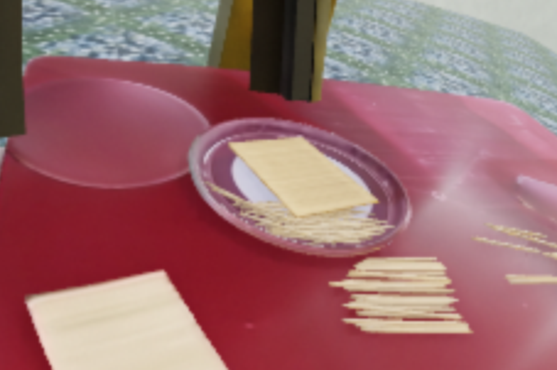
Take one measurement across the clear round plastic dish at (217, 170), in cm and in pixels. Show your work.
Physical size: about 14.3 cm
Edge pixels: (189, 150), (406, 223)
Size in pixels = sqrt((406 - 189)^2 + (223 - 150)^2) = 229 px
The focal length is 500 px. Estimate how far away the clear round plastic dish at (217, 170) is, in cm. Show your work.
Distance from the camera = focal length * physical size / size in pixels = 500 * 14.3 / 229 = 31.2 cm
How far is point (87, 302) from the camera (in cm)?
19.4
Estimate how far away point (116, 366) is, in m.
0.173
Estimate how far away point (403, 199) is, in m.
0.316
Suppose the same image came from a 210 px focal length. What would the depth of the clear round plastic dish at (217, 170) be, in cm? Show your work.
Distance from the camera = focal length * physical size / size in pixels = 210 * 14.3 / 229 = 13.1 cm
